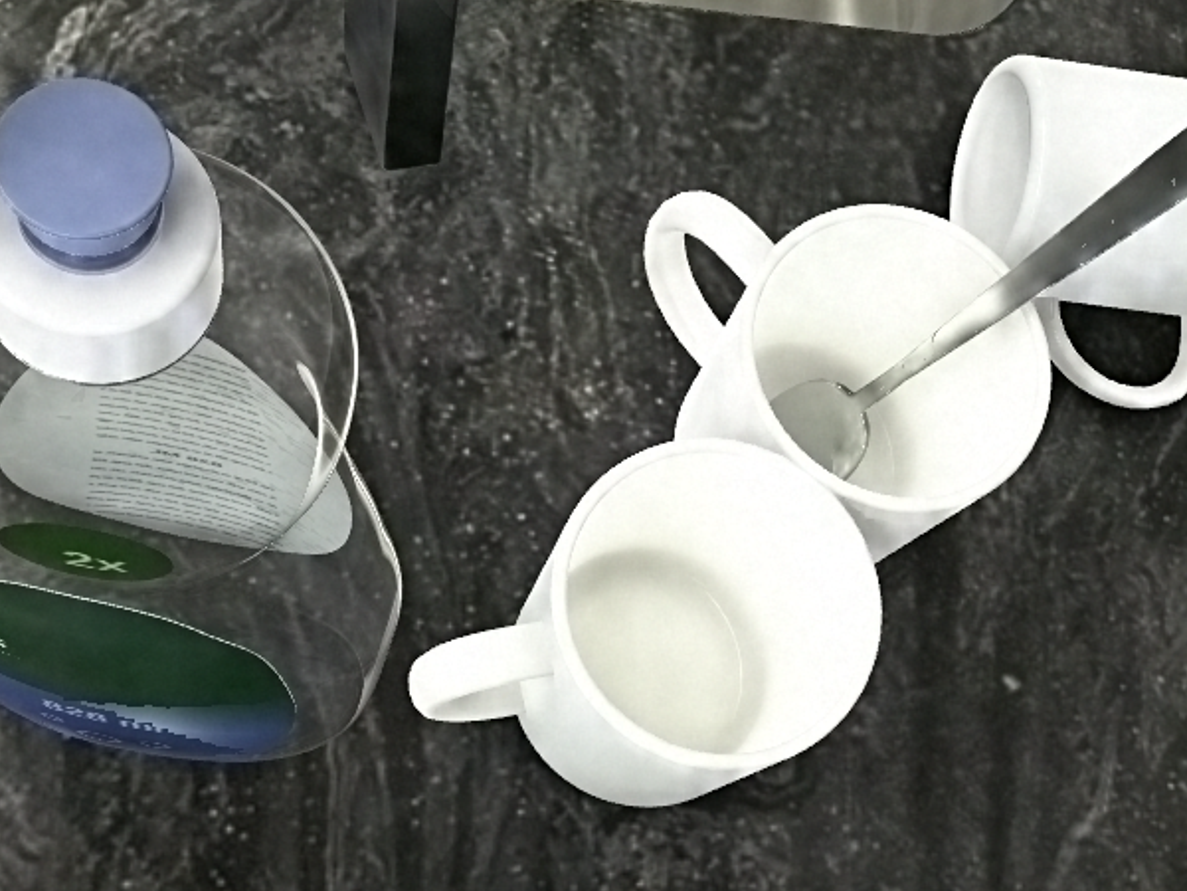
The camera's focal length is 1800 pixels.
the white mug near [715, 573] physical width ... 7.0 centimeters
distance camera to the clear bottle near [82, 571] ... 26.9 centimeters
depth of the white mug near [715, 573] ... 49.1 centimeters
